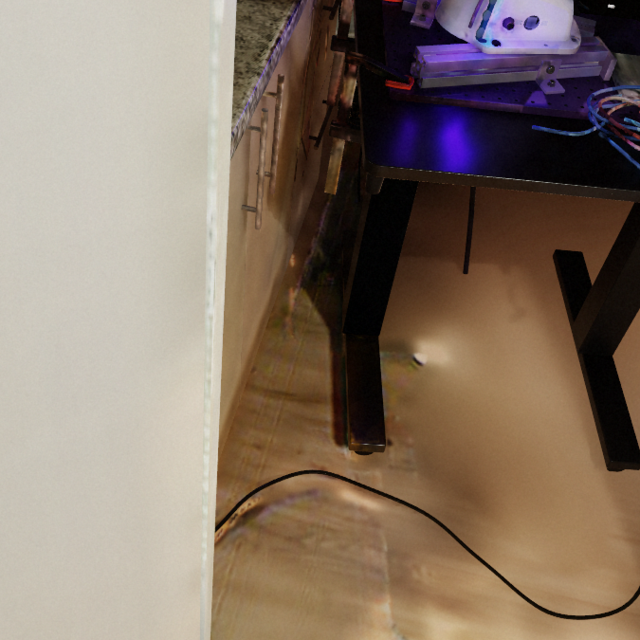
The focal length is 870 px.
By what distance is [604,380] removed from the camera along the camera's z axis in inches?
72.22

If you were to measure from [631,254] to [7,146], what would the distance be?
4.870 feet

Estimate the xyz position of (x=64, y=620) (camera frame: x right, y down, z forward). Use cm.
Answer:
(-19.8, 23.3, 67.8)

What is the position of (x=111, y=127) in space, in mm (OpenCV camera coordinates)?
(-95, -87, 393)

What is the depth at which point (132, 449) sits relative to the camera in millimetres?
584

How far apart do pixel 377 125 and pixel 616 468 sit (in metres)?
0.944

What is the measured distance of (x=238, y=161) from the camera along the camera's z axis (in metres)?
1.193

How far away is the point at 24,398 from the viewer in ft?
1.557

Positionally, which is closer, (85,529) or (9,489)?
(9,489)

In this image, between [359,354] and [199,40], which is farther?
[359,354]

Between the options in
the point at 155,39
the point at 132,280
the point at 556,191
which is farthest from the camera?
the point at 556,191

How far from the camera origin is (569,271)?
2.050 m

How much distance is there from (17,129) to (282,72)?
1058 millimetres

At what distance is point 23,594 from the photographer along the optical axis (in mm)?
610

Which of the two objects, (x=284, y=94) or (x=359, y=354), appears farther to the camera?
(x=359, y=354)

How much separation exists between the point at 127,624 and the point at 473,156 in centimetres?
75.3

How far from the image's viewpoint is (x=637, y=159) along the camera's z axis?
123.3cm

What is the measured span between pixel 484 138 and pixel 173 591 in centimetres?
75.8

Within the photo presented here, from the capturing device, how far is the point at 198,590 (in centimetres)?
82.8

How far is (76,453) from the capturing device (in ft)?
1.779

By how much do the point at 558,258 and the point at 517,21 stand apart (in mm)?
910

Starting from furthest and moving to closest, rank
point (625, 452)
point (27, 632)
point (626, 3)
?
1. point (625, 452)
2. point (626, 3)
3. point (27, 632)

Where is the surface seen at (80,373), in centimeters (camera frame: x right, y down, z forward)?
(-13.6, 3.0, 49.3)
